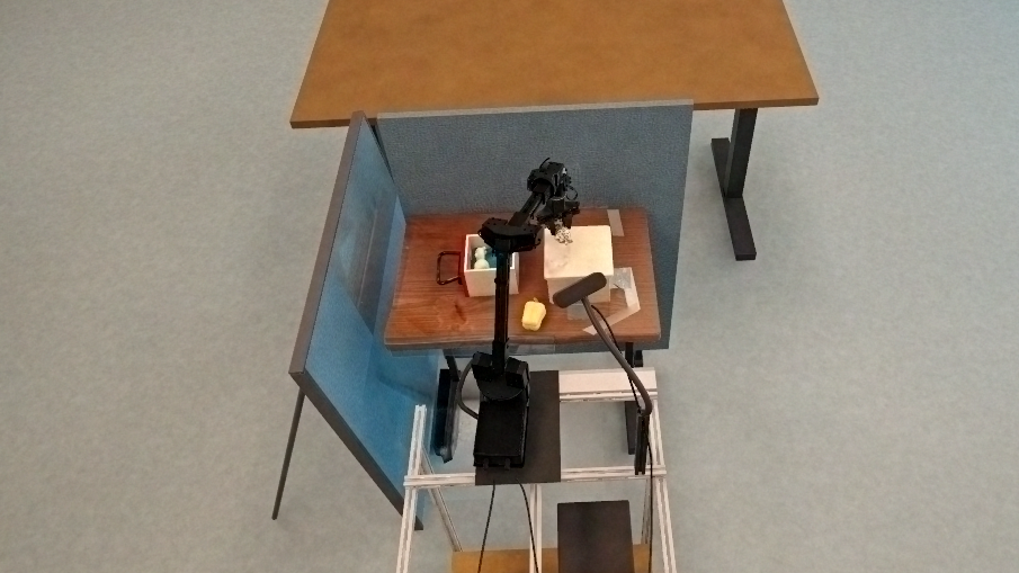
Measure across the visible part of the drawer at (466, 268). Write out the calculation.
Actual size ≈ 14.2 cm
Endpoints: (466, 235), (466, 297)
Size in the image = 297 − 235 = 62 px
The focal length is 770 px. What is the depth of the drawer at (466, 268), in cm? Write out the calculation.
Depth = focal length × actual size / size in the image = 770 × 14.2 / 62 = 176.4 cm
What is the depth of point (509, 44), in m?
2.40
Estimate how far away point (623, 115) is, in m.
1.72
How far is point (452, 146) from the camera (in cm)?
177.8
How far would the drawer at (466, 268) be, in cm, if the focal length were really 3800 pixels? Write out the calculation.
Depth = focal length × actual size / size in the image = 3800 × 14.2 / 62 = 870.3 cm
